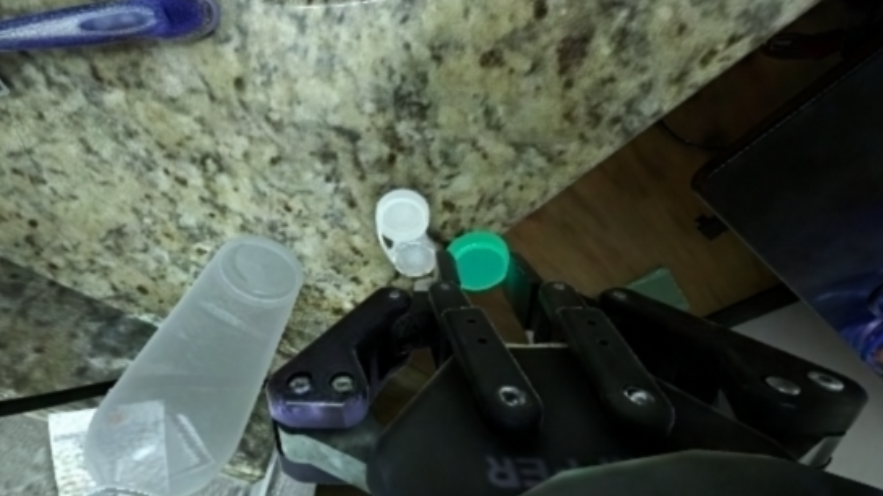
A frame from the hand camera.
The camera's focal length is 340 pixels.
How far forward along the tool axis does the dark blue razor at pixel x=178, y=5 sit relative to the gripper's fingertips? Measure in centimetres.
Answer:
1.3 centimetres
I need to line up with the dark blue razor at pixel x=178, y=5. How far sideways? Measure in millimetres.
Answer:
129 millimetres left
